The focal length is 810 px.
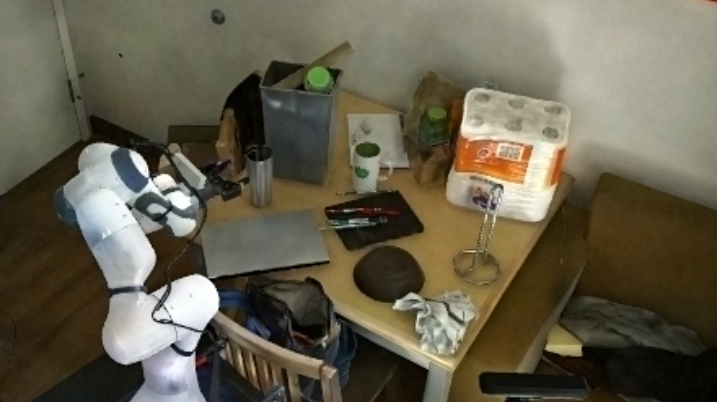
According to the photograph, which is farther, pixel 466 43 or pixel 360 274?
pixel 466 43

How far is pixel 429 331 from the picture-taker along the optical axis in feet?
6.951

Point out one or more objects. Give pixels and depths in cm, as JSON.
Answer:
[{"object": "steel tumbler", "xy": [263, 173], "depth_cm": 238.7}, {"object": "paper towel pack", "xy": [489, 124], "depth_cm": 237.4}, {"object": "dark cloth", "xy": [670, 383], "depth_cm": 235.8}, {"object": "silver laptop", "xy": [274, 253], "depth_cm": 230.9}, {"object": "grey cloth", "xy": [584, 323], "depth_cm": 250.3}]

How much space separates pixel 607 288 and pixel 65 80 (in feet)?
8.186

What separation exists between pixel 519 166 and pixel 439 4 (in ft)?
1.926

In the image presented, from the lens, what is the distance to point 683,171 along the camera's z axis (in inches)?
97.63

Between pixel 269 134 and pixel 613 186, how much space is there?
1057 mm

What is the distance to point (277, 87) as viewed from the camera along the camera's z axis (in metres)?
2.399

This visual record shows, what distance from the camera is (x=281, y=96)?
2.362 meters

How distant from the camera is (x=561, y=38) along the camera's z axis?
95.65 inches

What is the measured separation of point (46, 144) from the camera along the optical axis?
12.084ft

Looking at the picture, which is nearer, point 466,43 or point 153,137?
point 466,43

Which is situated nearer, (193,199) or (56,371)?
(193,199)

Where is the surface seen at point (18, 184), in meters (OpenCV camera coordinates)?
(-1.551, -0.074, 3.614)

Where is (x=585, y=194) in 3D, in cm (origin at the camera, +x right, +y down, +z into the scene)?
(73.2, -2.1, 270.2)

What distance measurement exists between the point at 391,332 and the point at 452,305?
17.4cm

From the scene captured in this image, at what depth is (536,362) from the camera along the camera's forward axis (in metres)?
2.505

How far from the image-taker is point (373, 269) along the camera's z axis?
2.240 meters
